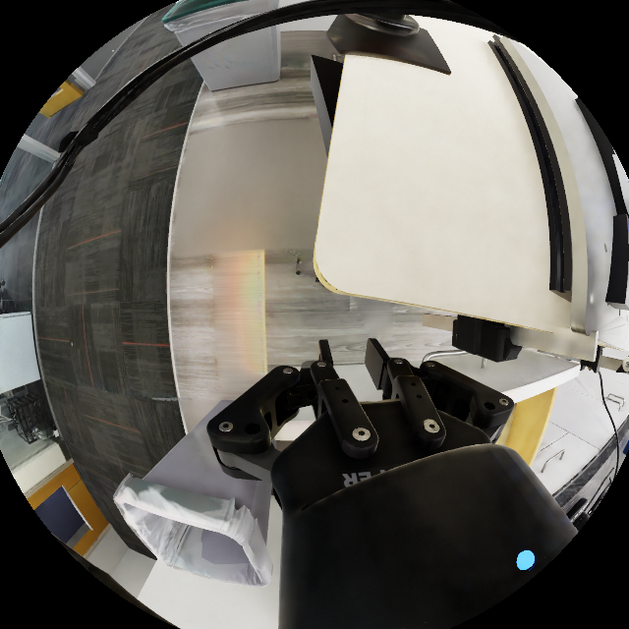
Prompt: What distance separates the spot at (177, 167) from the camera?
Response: Around 37.5 inches.

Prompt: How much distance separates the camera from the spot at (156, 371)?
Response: Around 40.8 inches.

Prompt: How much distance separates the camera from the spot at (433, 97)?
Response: Around 3.6 inches.

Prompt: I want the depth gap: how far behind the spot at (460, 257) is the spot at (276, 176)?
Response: Around 34.6 inches.

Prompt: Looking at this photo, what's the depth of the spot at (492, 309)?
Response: Around 4.0 inches.

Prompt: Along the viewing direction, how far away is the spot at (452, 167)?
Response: Around 3.8 inches.

